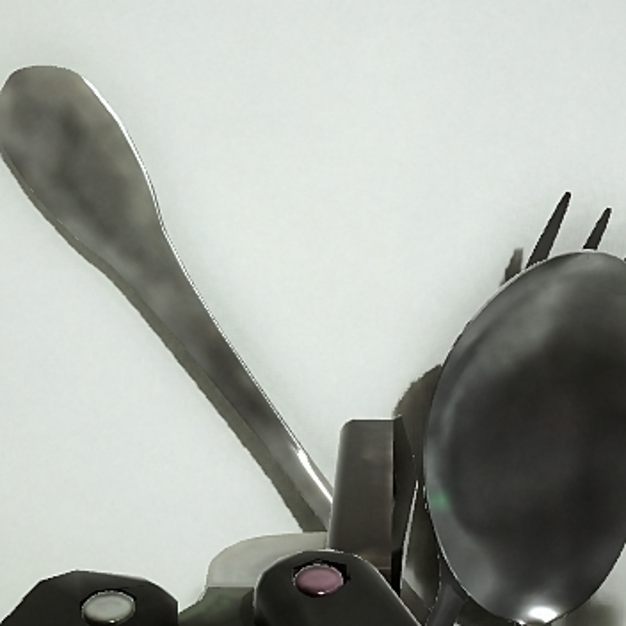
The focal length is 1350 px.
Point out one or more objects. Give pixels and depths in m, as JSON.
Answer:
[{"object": "spoon", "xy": [529, 463], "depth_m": 0.213}, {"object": "utensil", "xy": [73, 157], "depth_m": 0.213}]

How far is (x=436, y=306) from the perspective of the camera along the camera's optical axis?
0.216 meters

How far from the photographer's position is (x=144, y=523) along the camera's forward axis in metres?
0.222

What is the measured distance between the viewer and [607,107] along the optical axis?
8.32 inches

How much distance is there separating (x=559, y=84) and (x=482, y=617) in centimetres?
8.7

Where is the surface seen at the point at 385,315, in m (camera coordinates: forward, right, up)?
(0.217, 0.012, 0.000)

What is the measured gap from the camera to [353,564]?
0.399ft

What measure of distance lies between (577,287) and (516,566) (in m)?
0.049

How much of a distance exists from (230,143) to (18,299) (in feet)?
0.139

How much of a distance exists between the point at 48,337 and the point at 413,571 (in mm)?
71

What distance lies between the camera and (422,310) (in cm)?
21.6

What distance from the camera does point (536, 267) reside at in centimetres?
18.7

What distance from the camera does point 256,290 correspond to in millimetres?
217

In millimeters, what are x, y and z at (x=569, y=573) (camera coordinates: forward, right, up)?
(215, 41, -42)

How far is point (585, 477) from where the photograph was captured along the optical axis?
0.704 feet
